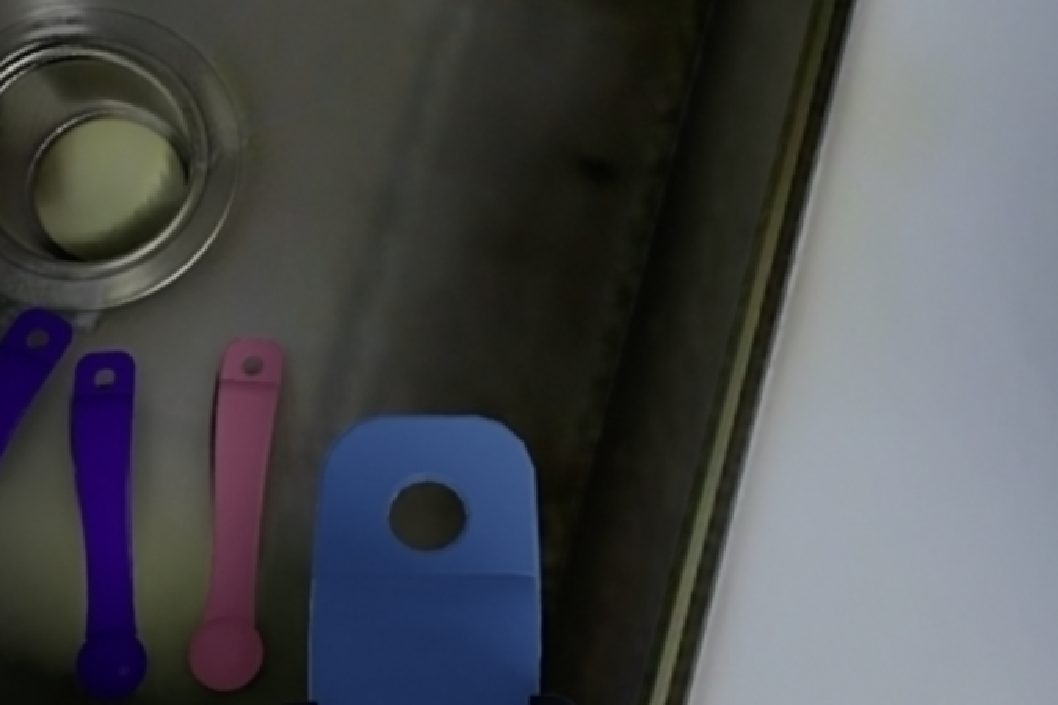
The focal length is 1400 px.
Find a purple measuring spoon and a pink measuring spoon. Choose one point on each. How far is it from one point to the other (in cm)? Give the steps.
Purple measuring spoon: pixel (102, 519), depth ≈ 42.3 cm
Pink measuring spoon: pixel (239, 445), depth ≈ 42.6 cm
Difference in the image plane ≈ 4.6 cm
Depth difference = 42.6 − 42.3 = 0.3 cm
Distance = √(difference in the image plane² + depth difference²) = √(4.6² + 0.3²) = 4.6 cm
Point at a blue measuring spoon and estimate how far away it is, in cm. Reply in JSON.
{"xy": [398, 636], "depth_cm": 11.0}
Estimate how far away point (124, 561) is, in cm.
42.4
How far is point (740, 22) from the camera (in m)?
0.358
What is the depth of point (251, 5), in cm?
46.0
